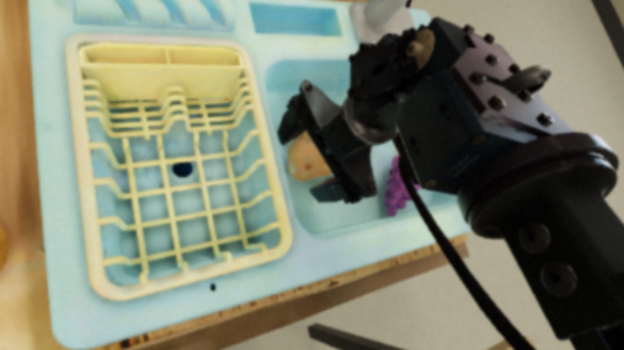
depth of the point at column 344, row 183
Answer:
261mm
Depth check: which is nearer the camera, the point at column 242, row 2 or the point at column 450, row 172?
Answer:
the point at column 450, row 172
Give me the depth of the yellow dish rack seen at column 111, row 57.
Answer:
241mm
